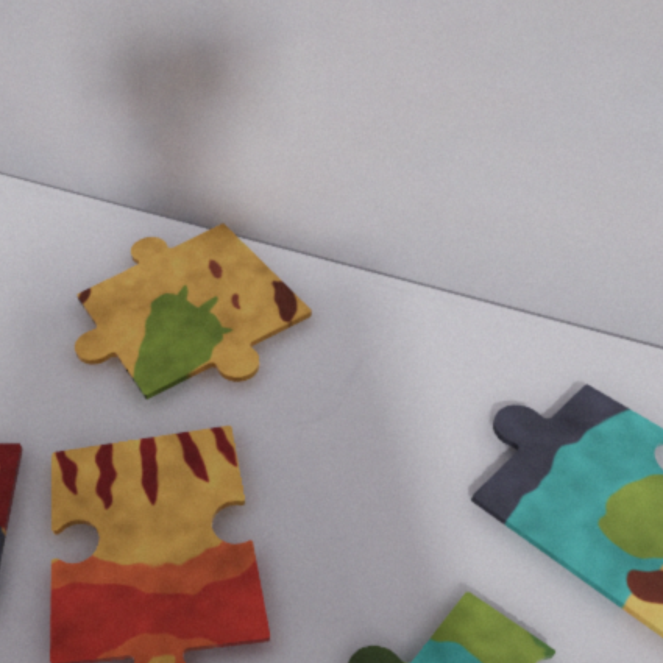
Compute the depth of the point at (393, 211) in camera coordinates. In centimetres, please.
Roughly 24.5 centimetres.

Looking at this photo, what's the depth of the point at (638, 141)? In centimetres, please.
About 20.5 centimetres.

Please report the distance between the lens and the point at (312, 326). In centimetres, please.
Approximately 24.5 centimetres.

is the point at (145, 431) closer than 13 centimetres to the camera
no

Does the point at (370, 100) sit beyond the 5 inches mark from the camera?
yes

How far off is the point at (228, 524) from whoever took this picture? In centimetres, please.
I'd say 19.5 centimetres.

